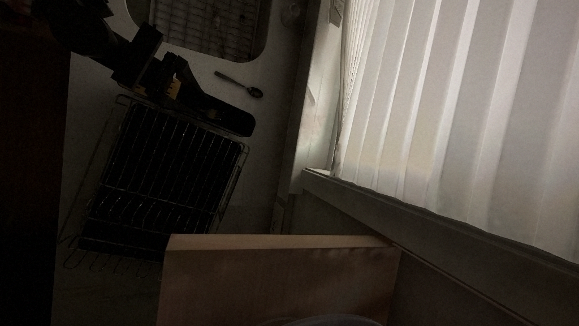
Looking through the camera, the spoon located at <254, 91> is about 73.4 centimetres away.
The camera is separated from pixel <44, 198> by 127.5 centimetres.
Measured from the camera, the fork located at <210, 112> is 54.1 centimetres away.
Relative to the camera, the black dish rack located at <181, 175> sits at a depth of 64.5 centimetres.
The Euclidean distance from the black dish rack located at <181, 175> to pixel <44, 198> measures 130.1 centimetres.
